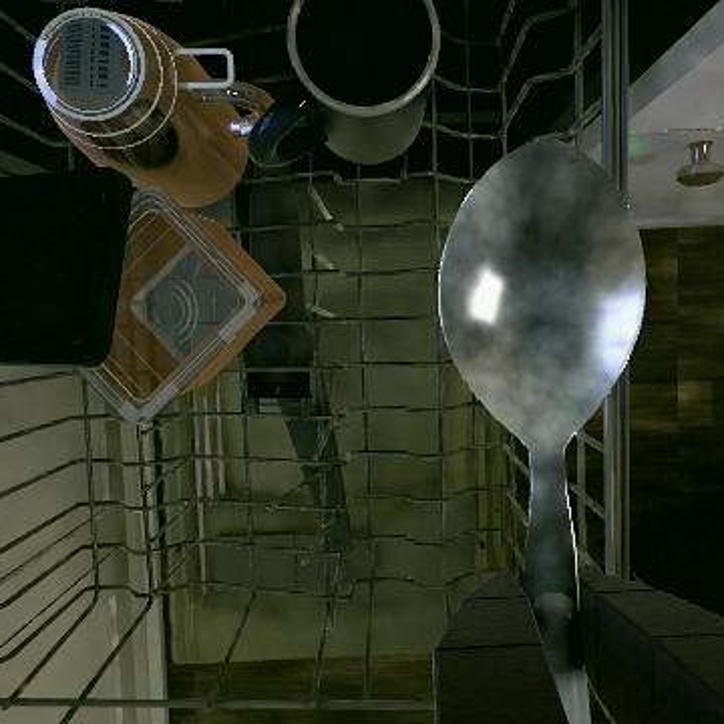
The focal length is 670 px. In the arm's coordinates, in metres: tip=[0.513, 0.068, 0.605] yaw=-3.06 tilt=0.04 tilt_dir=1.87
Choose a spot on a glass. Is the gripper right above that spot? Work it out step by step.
Glass: at (133, 107)
Spot straight below the gripper: (414, 370)
Error right in the picture: about -0.139 m
Error up in the picture: about 0.164 m
Picture right, in the arm's axes = (cos(yaw), sin(yaw)) = (cos(-3.06), sin(-3.06)) = (-0.997, -0.082)
Picture up, in the arm's axes = (-sin(yaw), cos(yaw)) = (0.082, -0.997)
Move = error right * picture right + error up * picture up = -0.139 * (-0.997, -0.082) + 0.164 * (0.082, -0.997) = (0.152, -0.152) m
Goal = tip + move = (0.513, 0.068) + (0.152, -0.152) = (0.665, -0.084) m
Length of the move = sqrt(0.152^2 + (-0.152)^2) = 0.215 m
Lined up (within 0.02 m)? 0.215 >= 0.02, so no
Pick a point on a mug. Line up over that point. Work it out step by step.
Mug: at (383, 53)
Spot straight below the gripper: (414, 370)
Error right in the picture: about -0.026 m
Error up in the picture: about 0.192 m
Picture right, in the arm's axes = (cos(yaw), sin(yaw)) = (cos(-3.06), sin(-3.06)) = (-0.997, -0.082)
Picture up, in the arm's axes = (-sin(yaw), cos(yaw)) = (0.082, -0.997)
Move = error right * picture right + error up * picture up = -0.026 * (-0.997, -0.082) + 0.192 * (0.082, -0.997) = (0.042, -0.189) m
Goal = tip + move = (0.513, 0.068) + (0.042, -0.189) = (0.555, -0.121) m
Length of the move = sqrt(0.042^2 + (-0.189)^2) = 0.194 m
Lined up to begin with (within 0.02 m)? 0.194 >= 0.02, so no
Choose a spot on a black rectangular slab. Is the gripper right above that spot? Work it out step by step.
Black rectangular slab: at (7, 288)
Spot straight below the gripper: (414, 370)
Error right in the picture: about -0.224 m
Error up in the picture: about 0.090 m
Picture right, in the arm's axes = (cos(yaw), sin(yaw)) = (cos(-3.06), sin(-3.06)) = (-0.997, -0.082)
Picture up, in the arm's axes = (-sin(yaw), cos(yaw)) = (0.082, -0.997)
Move = error right * picture right + error up * picture up = -0.224 * (-0.997, -0.082) + 0.090 * (0.082, -0.997) = (0.231, -0.071) m
Goal = tip + move = (0.513, 0.068) + (0.231, -0.071) = (0.744, -0.003) m
Length of the move = sqrt(0.231^2 + (-0.071)^2) = 0.242 m
Lined up (within 0.02 m)? 0.242 >= 0.02, so no
